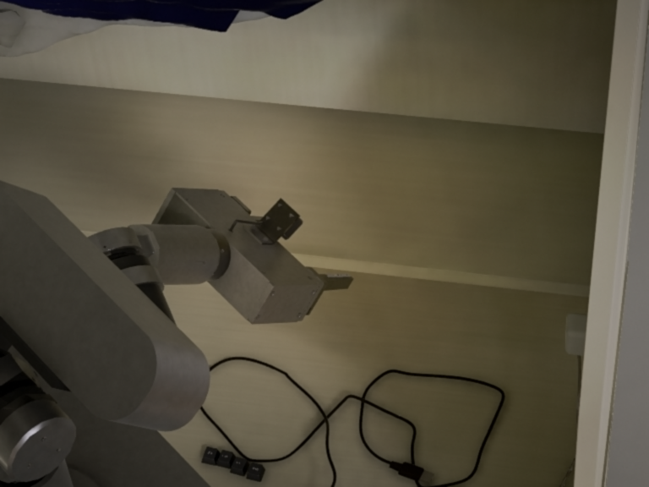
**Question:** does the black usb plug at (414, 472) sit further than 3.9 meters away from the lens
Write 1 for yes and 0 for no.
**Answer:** 0

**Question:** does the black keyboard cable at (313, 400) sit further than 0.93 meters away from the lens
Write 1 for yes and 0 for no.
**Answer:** 1

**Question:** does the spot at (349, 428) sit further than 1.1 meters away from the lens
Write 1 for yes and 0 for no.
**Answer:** 1

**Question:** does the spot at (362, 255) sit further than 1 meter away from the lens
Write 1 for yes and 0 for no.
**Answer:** 1

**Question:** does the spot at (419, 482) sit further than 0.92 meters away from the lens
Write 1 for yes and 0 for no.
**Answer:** 1

